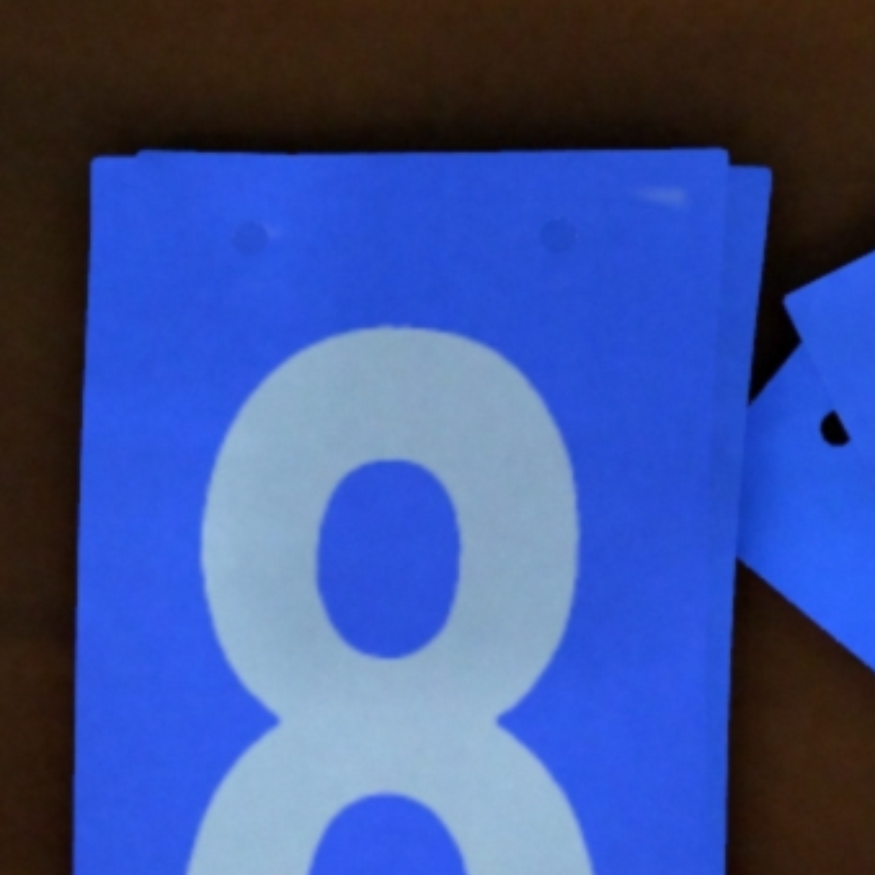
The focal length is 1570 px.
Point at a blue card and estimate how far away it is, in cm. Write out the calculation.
Location: (414, 734)
Opposite edges: (75, 722), (706, 722)
Apparent size = 706 - 75 = 631 px
Real size: about 7.8 cm
Depth = focal length * real size / apparent size = 1570 * 7.8 / 631 = 19.4 cm
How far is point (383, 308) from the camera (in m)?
0.197
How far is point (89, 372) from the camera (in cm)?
19.8
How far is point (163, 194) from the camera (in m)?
0.198
